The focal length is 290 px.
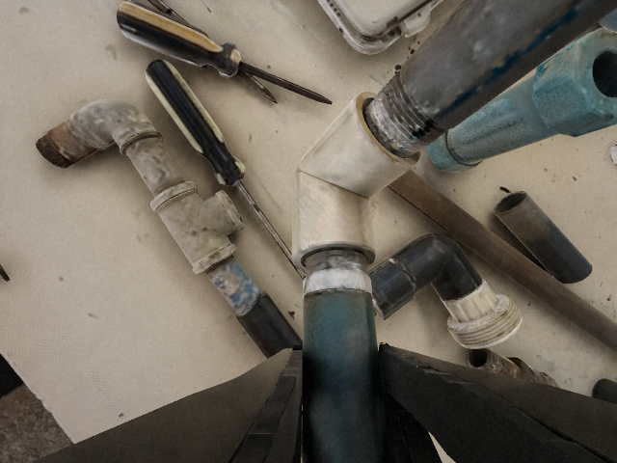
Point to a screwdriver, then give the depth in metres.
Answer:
(162,76), 0.190 metres

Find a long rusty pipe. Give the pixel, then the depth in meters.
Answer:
[487,246], 0.233 meters

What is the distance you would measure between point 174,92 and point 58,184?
0.331ft

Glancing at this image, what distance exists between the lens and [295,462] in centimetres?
6.2

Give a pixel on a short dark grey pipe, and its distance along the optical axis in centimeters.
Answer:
(527,225), 23.6 centimeters

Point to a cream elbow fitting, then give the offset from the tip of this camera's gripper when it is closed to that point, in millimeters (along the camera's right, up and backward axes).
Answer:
(335, 157), offset (-1, 61, -4)

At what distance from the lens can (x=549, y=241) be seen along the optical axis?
23.7 centimetres

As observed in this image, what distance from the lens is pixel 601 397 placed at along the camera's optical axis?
26.5cm

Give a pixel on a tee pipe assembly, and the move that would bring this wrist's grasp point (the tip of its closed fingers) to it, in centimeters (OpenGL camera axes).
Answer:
(181,206), offset (-8.7, 5.4, -9.7)

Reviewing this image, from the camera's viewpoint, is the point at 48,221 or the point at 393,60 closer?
the point at 48,221

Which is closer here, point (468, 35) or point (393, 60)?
point (468, 35)

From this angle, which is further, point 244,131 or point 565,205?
point 565,205

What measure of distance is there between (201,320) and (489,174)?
268 mm

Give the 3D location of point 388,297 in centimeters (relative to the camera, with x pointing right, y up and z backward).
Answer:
(5.5, -4.5, -20.1)

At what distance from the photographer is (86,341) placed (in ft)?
0.649

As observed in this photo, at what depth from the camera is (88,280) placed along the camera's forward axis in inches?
7.83

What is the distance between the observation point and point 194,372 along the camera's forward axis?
210 mm

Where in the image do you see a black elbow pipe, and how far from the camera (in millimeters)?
[407,272], 206 millimeters

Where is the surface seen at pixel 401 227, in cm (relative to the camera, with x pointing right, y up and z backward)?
(7.7, 0.4, -24.2)

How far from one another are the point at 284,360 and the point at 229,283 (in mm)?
133

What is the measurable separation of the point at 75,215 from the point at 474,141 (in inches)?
10.91

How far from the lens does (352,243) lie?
8.4 centimetres

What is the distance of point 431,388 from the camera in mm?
47
